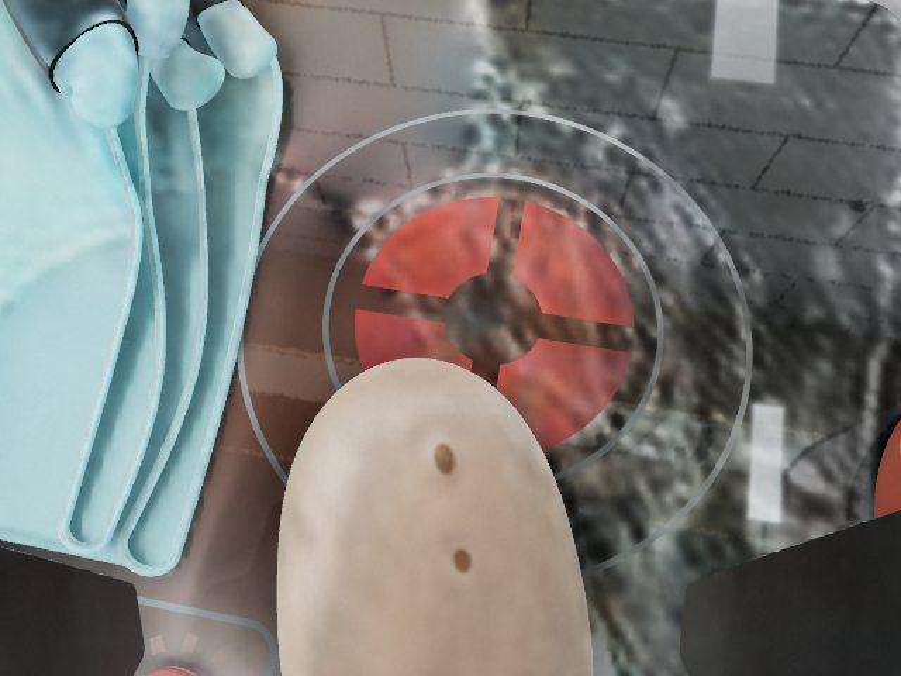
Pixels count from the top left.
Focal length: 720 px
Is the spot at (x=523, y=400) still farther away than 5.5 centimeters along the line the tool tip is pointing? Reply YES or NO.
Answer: NO
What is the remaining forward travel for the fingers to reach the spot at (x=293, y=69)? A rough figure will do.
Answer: approximately 8 centimeters
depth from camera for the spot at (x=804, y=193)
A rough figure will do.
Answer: approximately 14 centimeters
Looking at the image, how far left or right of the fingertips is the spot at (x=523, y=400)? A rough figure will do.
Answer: right 2 centimeters
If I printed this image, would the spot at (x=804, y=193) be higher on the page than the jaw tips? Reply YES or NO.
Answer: YES
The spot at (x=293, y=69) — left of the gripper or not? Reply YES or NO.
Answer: YES
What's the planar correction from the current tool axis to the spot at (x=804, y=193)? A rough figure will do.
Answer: right 7 centimeters; up 5 centimeters
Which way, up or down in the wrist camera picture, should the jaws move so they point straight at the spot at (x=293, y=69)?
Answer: up
